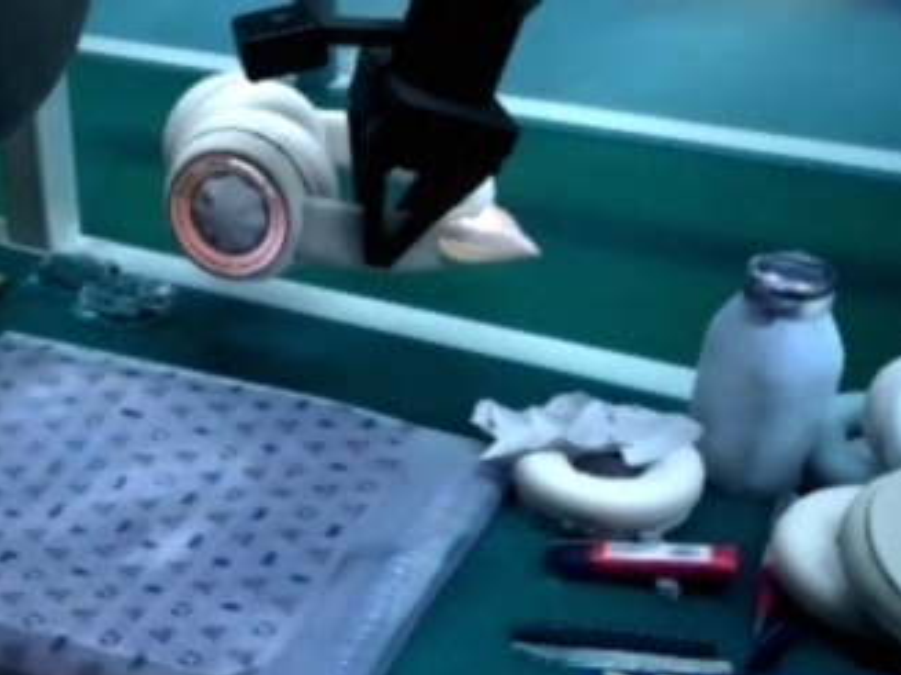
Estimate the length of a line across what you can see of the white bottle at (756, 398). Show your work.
Physical size ≈ 6.7 cm
Edges: (694, 384), (829, 416)
Size in pixels = √((829 − 694)² + (416 − 384)²) = 139 px
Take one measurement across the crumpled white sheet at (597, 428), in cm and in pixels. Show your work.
Physical size ≈ 11.3 cm
Edges: (477, 428), (702, 428)
Size in pixels = 702 − 477 = 225 px
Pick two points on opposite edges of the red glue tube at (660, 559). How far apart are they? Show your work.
Physical size ≈ 6.7 cm
Edges: (587, 557), (735, 563)
Size in pixels = √((735 − 587)² + (563 − 557)²) = 148 px
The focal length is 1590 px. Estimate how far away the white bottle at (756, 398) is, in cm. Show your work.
Depth = focal length × physical size / size in pixels = 1590 × 6.7 / 139 = 76.6 cm
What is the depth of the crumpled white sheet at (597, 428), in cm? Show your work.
Depth = focal length × physical size / size in pixels = 1590 × 11.3 / 225 = 79.9 cm
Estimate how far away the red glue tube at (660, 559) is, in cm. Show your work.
Depth = focal length × physical size / size in pixels = 1590 × 6.7 / 148 = 72.0 cm
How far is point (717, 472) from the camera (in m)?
0.818
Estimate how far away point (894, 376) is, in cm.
79.3
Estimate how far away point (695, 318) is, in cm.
100.0
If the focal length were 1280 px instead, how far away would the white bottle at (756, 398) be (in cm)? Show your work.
Depth = focal length × physical size / size in pixels = 1280 × 6.7 / 139 = 61.7 cm
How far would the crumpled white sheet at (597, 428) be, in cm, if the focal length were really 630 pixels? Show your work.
Depth = focal length × physical size / size in pixels = 630 × 11.3 / 225 = 31.6 cm
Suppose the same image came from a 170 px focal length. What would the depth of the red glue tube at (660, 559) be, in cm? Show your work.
Depth = focal length × physical size / size in pixels = 170 × 6.7 / 148 = 7.7 cm
